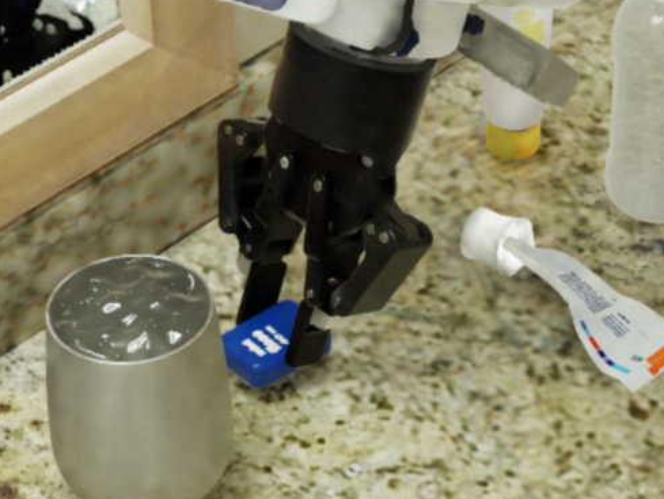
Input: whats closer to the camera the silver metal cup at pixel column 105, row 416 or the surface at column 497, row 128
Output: silver metal cup at pixel column 105, row 416
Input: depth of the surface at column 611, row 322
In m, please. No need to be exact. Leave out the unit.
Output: 1.3
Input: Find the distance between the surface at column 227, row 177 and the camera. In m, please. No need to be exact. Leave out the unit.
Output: 1.3
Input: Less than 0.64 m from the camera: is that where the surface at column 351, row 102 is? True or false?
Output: false
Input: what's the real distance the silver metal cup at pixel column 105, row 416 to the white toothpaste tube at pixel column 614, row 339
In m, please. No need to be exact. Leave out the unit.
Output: 0.3
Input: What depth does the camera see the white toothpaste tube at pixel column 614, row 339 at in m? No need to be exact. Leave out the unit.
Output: 1.3
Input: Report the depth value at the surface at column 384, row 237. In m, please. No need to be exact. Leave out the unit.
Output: 1.2
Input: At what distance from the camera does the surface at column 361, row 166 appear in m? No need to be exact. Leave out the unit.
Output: 1.2
